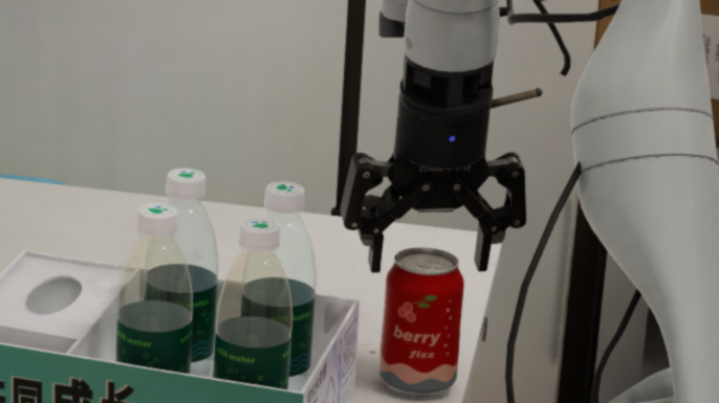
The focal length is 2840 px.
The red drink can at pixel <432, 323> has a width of 0.07 metres.
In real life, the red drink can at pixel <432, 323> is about 0.13 metres long.
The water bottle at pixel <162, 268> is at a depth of 2.24 metres.
